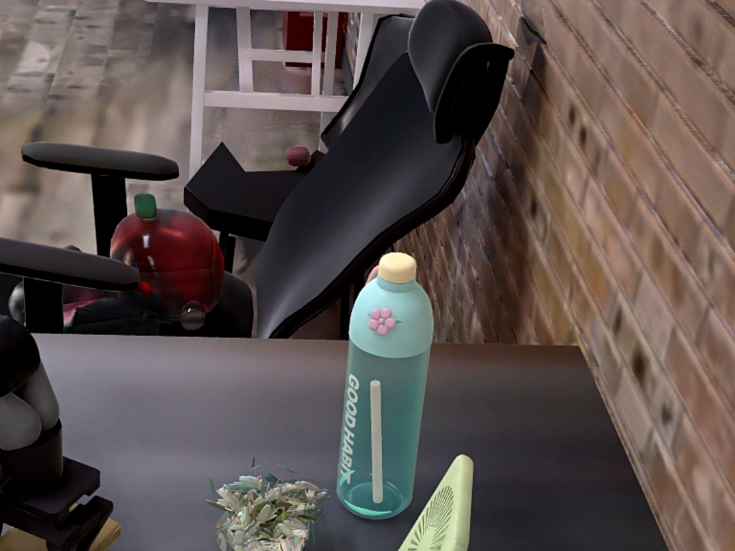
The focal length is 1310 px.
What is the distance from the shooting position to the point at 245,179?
8.727 ft

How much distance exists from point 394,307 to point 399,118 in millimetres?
974

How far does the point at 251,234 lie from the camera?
2.520 m

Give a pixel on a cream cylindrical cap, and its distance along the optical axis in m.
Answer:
(403, 262), 1.187 m

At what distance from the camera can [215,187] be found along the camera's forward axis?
2.616 m

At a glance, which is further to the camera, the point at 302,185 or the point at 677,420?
the point at 302,185

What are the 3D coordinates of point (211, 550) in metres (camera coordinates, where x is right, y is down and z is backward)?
(-0.147, 0.259, -1.238)

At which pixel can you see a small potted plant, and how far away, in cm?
(261, 512), 118.3 cm

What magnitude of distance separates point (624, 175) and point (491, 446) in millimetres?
346

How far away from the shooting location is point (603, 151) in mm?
1581

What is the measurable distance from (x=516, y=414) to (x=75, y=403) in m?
0.489

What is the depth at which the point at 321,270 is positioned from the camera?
1.949 m

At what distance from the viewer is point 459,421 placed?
4.791 ft

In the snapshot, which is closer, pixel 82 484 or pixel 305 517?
pixel 82 484

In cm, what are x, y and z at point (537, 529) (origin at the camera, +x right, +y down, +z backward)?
(16.9, 25.2, -130.5)

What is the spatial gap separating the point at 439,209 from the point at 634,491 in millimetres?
548

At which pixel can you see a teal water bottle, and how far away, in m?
[367, 453], 1.254 m

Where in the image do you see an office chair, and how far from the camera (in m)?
(351,221), 2.017 m

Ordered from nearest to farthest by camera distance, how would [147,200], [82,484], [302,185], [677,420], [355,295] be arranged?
[82,484]
[677,420]
[147,200]
[302,185]
[355,295]

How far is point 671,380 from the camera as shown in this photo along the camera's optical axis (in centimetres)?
134.0

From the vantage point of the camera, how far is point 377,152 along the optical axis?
2117 mm

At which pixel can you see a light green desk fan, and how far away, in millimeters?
[437, 529], 1100 millimeters
